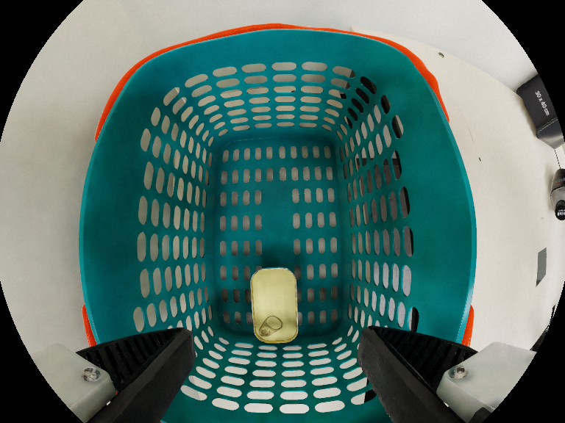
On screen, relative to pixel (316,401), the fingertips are higher.
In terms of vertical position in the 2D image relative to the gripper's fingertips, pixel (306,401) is further down.
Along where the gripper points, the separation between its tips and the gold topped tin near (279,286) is 5.7 inches.
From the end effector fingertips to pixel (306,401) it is 4.8 inches.
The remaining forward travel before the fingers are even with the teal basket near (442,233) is 0.5 inches.
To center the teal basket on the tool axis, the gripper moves 4.3 inches right and 2.3 inches up.
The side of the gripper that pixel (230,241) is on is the left.
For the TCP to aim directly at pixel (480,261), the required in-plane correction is 8.6 inches right and 0.9 inches up.
